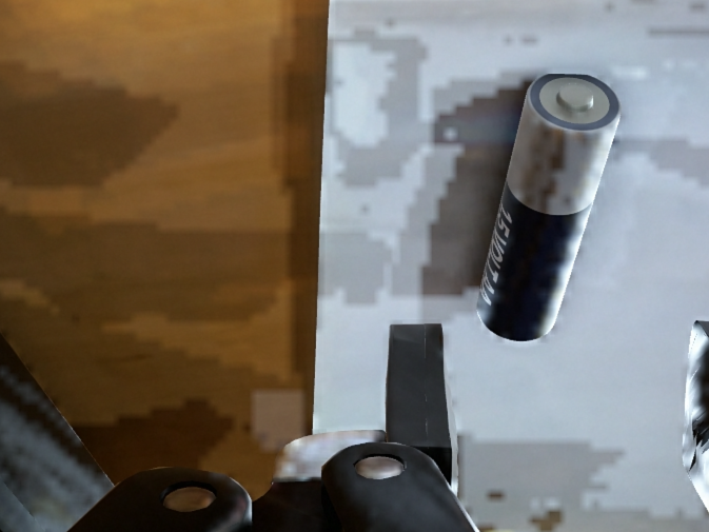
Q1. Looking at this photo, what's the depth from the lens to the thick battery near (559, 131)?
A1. 7.2 inches.

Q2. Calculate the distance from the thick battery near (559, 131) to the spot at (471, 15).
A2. 0.8 inches.

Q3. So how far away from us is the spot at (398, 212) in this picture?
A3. 8.4 inches.

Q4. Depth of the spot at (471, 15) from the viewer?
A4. 7.1 inches.

